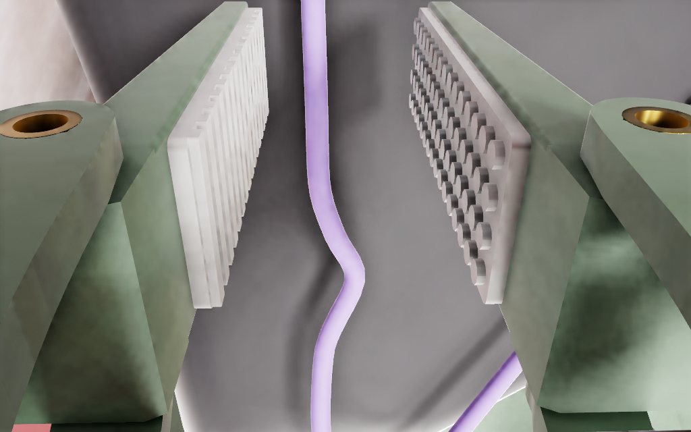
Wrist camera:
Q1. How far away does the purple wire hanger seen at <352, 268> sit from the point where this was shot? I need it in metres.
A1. 0.144

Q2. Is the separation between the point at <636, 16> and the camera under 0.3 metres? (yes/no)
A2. Yes.

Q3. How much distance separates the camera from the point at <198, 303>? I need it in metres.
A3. 0.066

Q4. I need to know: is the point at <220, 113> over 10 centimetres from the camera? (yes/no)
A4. No.

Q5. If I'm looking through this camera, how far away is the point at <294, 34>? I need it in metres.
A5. 0.141

